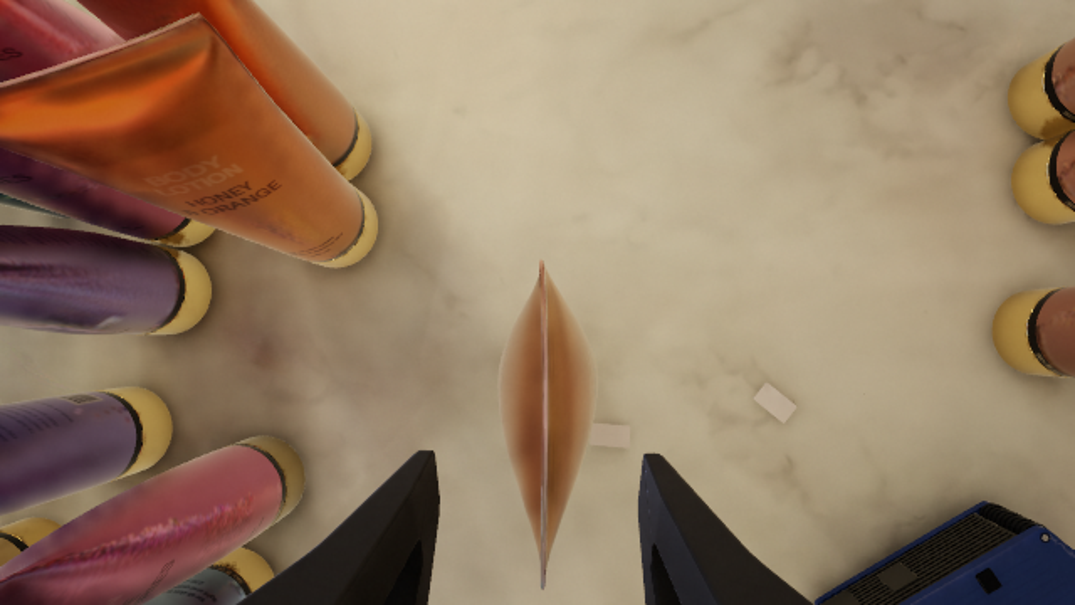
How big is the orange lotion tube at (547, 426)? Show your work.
True span ≈ 6.9 cm
Edge pixels: (547, 272), (547, 560)
Span in pixels = 560 - 272 = 288 px
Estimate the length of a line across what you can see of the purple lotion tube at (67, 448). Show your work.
True span ≈ 4.6 cm
Edge pixels: (59, 394), (74, 493)
Span in pixels = sqrt((74 - 59)^2 + (493 - 394)^2) = 100 px
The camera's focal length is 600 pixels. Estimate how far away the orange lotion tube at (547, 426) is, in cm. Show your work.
Distance = focal length * true span / span in pixels = 600 * 6.9 / 288 = 14.4 cm
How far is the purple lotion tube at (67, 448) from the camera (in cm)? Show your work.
Distance = focal length * true span / span in pixels = 600 * 4.6 / 100 = 27.6 cm
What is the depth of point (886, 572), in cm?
31.0
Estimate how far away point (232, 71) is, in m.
0.164
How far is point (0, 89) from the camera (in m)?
0.144
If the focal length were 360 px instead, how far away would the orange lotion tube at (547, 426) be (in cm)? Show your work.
Distance = focal length * true span / span in pixels = 360 * 6.9 / 288 = 8.6 cm
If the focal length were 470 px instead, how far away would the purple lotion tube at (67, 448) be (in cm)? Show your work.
Distance = focal length * true span / span in pixels = 470 * 4.6 / 100 = 21.6 cm
